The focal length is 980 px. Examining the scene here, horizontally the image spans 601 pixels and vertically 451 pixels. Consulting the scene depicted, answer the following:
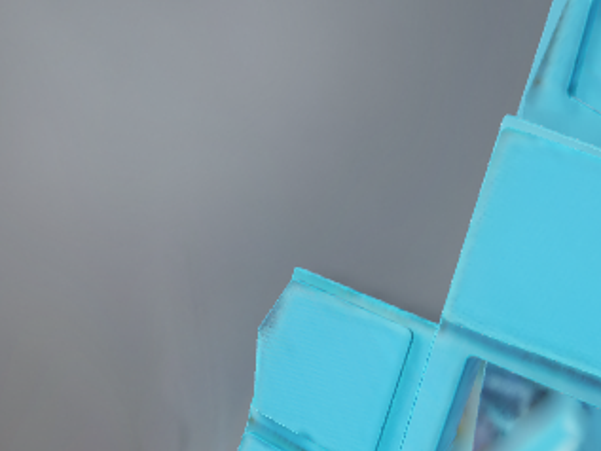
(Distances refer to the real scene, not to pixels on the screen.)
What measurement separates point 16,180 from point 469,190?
0.148 meters

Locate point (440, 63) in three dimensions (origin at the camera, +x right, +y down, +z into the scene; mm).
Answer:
(32, -36, 224)

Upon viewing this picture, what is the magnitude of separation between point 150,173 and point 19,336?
2.73 inches

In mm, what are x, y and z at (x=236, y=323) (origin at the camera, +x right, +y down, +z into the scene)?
(-16, 25, 253)

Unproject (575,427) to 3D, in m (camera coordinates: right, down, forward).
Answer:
(0.056, 0.041, 0.193)

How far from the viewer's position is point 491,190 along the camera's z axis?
201 mm

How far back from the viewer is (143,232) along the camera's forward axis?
0.897 feet

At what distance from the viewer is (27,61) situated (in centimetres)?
30.3

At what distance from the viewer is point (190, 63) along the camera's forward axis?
267 millimetres

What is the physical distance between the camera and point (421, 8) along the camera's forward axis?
22.8cm

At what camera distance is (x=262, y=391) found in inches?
9.40

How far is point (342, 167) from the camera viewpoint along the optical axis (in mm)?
238

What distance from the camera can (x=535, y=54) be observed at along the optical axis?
0.692ft

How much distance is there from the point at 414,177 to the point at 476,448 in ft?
0.208

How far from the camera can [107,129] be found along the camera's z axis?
283 mm
